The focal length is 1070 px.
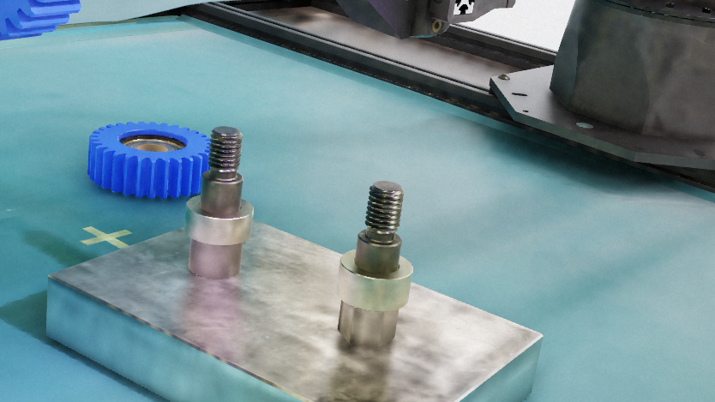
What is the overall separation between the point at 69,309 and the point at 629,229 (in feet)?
1.05

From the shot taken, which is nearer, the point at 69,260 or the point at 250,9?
the point at 69,260

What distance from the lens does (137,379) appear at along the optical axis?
1.211 feet

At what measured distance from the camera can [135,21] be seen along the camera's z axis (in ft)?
2.93

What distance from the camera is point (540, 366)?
1.381 ft

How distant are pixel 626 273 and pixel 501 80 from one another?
252 mm

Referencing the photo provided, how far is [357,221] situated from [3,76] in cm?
29.2

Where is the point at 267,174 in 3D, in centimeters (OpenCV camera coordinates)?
(-4.9, -1.5, 58.7)

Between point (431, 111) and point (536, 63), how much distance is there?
205 millimetres

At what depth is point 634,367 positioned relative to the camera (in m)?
0.43

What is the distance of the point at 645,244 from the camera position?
22.09 inches

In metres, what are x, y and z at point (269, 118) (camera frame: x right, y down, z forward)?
(-0.056, -0.053, 0.686)

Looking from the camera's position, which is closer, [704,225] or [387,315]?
[387,315]

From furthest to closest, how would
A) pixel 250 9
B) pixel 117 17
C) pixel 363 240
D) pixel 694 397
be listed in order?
pixel 250 9
pixel 117 17
pixel 694 397
pixel 363 240

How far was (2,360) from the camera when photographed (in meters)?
0.38

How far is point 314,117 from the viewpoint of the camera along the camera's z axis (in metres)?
0.70

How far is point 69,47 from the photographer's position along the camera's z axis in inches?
31.03
